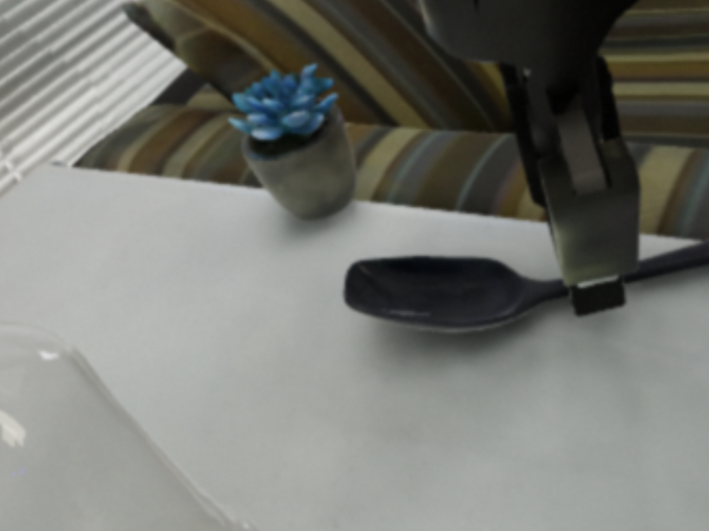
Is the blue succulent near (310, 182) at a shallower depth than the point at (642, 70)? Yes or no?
yes
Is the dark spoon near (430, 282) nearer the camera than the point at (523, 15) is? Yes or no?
no
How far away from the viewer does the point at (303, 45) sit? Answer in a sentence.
It's about 685 mm away.
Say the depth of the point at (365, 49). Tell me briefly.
Approximately 712 mm.
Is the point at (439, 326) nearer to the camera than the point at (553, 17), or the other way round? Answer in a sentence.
The closer one is the point at (553, 17).
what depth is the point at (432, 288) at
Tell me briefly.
345 mm, roughly.
